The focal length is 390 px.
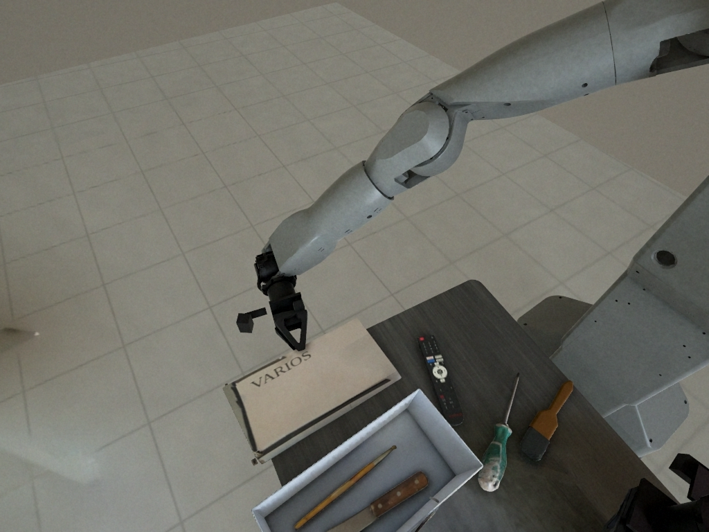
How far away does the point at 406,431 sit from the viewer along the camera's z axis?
0.686 m

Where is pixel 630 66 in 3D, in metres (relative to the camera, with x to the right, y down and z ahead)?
(0.368, -0.266, 0.524)

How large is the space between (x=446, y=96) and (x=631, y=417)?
3.261 ft

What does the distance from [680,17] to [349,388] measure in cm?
70.7

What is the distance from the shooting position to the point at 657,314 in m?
0.675

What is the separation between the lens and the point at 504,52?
591mm

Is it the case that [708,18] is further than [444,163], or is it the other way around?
[444,163]

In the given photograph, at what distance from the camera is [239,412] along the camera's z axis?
69.5 cm

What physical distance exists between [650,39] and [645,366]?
56.2 cm

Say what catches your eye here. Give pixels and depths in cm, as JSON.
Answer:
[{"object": "box", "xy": [452, 463], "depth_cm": 63.9}, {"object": "black remote control", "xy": [455, 418], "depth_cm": 69.7}, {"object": "green screwdriver", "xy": [488, 472], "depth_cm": 62.9}, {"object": "wide brush", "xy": [538, 444], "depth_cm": 67.5}, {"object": "knife", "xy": [383, 506], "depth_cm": 61.1}, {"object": "wooden stick", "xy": [367, 470], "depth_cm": 64.4}]

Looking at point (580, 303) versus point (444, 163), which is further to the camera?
point (580, 303)

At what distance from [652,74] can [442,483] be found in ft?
2.236

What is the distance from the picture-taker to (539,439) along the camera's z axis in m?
0.680

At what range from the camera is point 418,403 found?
0.650 m

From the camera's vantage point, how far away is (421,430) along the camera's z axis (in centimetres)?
68.8

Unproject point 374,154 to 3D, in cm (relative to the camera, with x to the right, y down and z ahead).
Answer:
(3.6, -20.2, 71.0)

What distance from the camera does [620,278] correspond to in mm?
706

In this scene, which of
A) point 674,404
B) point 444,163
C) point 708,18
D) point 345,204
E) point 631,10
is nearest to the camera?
point 708,18
